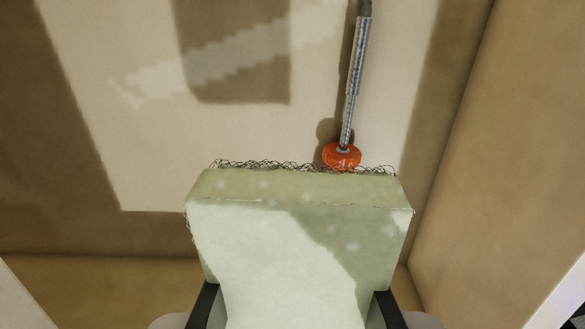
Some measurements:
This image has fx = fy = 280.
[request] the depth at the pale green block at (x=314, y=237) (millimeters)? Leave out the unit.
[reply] 85
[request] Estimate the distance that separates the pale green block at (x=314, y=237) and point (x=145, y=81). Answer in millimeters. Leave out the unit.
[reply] 187
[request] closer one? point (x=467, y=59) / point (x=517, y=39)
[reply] point (x=517, y=39)
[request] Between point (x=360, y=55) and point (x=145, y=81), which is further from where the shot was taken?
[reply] point (x=145, y=81)
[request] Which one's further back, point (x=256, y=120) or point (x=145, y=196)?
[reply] point (x=145, y=196)
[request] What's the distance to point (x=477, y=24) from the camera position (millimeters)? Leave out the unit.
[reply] 181
